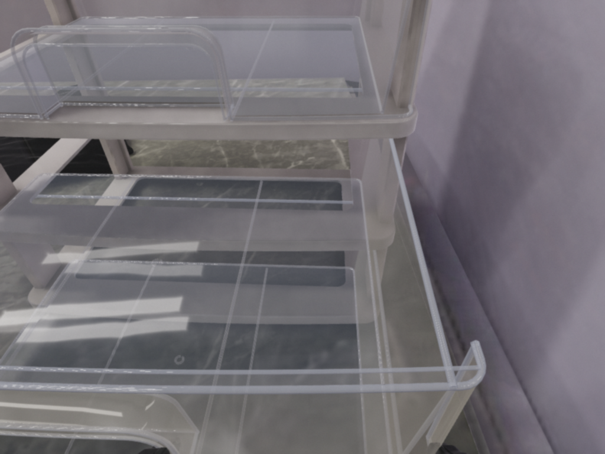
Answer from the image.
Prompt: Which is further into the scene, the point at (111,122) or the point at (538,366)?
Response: point at (538,366)

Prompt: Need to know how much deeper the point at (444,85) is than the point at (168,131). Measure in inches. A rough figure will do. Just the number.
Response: 8

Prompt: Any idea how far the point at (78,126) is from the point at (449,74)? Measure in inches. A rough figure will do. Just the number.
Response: 12

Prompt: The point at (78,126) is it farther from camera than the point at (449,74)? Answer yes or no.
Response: no

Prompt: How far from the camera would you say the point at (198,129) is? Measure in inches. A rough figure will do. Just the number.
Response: 6

